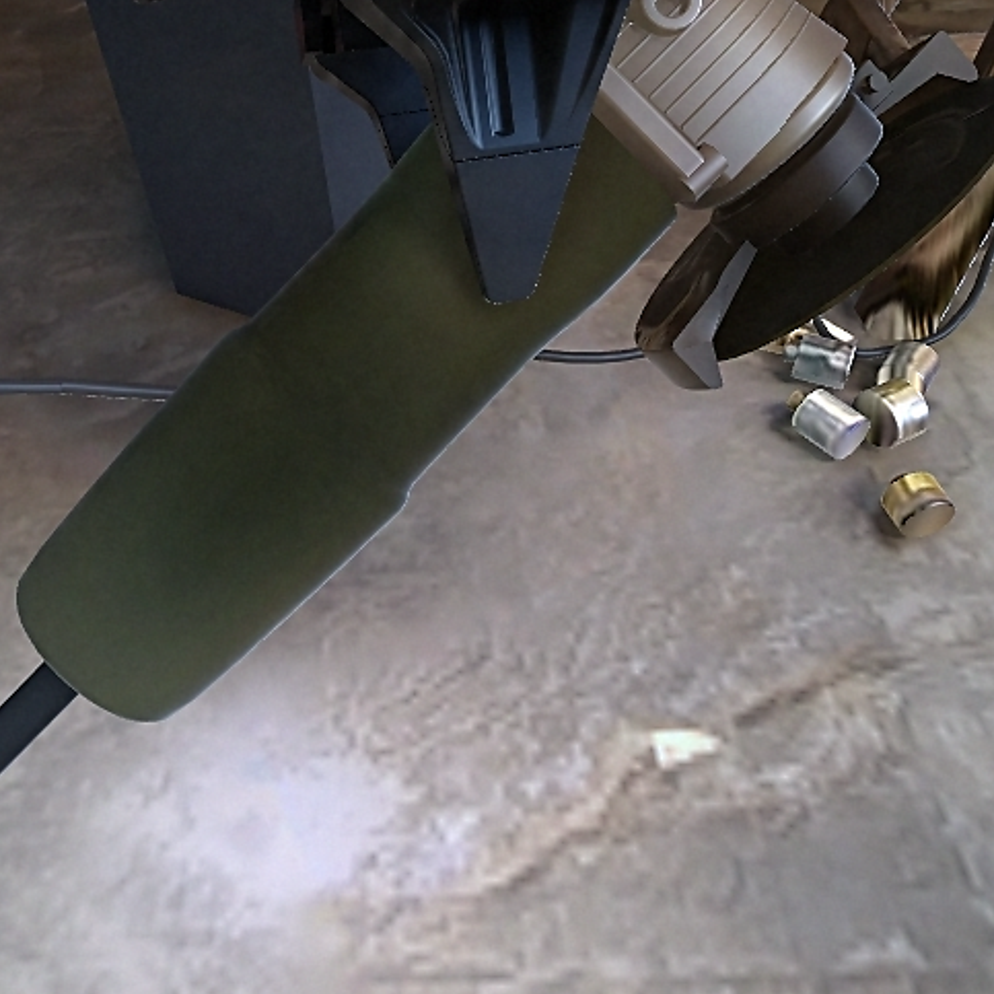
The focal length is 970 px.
Width of the short brass cylinder at [908, 494] please. Tell me briefly.
Answer:
Approximately 1.0in.
Need to know the nearer one: the angle grinder at [762, 149] or the short brass cylinder at [908, 494]. Answer in a sentence.
Answer:
It looks like the angle grinder is nearer.
